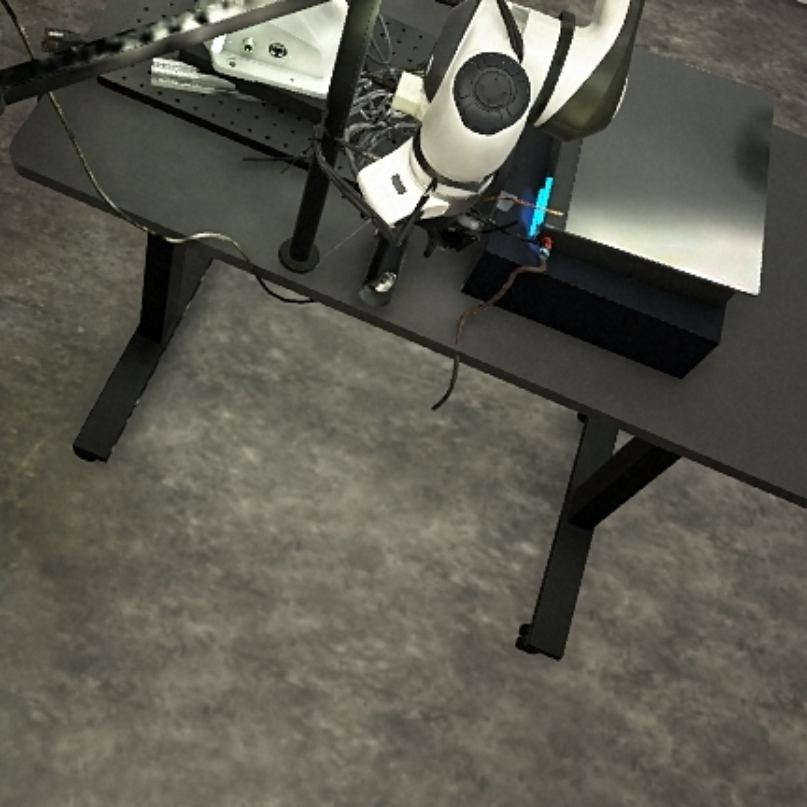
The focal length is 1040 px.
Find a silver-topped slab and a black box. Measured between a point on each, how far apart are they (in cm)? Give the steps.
Silver-topped slab: at (628, 184), depth: about 125.5 cm
Black box: at (630, 311), depth: about 123.2 cm
Gap in the image plane: about 15.5 cm
Depth gap = 125.5 - 123.2 = 2.3 cm
Total distance = sqrt(gap in the image plane^2 + depth gap^2) = sqrt(15.5^2 + 2.3^2) = 15.7 cm
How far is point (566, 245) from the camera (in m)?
1.225
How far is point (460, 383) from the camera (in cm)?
228.4
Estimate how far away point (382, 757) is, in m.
1.885
